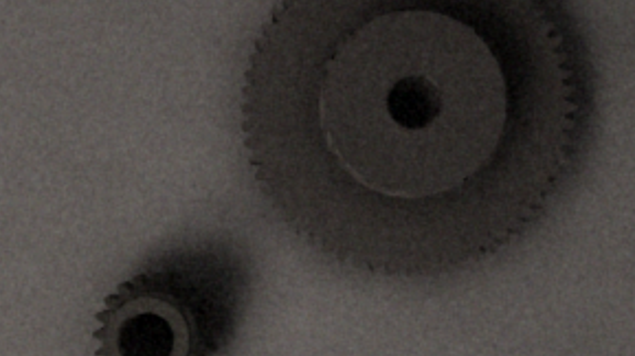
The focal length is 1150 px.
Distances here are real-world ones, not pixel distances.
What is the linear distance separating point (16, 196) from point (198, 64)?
4.4cm

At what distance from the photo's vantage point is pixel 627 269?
224mm

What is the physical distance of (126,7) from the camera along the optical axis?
0.225 meters

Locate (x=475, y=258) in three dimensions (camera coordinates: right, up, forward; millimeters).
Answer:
(29, -15, 214)

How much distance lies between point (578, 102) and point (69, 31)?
0.100m

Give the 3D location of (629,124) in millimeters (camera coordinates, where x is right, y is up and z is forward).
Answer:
(61, 10, 226)

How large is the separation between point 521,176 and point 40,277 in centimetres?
9.4

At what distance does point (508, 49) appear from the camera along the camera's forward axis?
0.216m

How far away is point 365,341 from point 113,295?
0.049m

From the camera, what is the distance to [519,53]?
0.216 meters

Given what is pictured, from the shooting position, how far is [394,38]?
8.06 inches

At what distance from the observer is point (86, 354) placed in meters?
0.221

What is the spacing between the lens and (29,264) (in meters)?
0.222

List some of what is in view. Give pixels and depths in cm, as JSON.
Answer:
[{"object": "large grey gear", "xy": [477, 93], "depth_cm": 20.4}, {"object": "small grey gear", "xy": [117, 341], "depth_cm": 20.1}]

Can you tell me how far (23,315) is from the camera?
0.222 m
